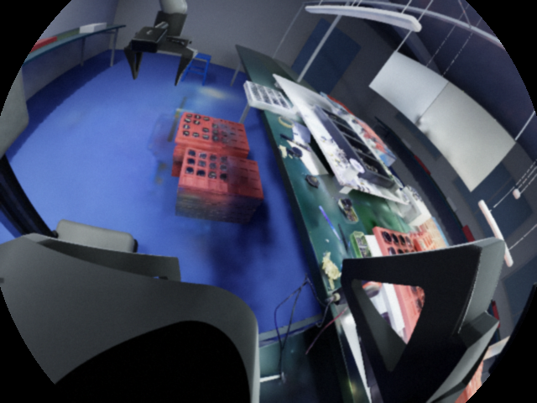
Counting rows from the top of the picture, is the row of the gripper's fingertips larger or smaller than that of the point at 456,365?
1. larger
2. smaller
2
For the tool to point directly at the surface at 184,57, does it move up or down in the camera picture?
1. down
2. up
2
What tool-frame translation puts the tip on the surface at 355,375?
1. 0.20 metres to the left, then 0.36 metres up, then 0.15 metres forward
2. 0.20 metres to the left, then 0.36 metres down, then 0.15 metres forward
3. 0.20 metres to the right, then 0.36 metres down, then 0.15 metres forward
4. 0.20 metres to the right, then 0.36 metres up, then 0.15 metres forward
3
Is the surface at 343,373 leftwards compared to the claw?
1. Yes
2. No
2
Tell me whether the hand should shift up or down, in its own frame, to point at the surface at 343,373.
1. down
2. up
1
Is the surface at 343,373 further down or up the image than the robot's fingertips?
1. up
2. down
2
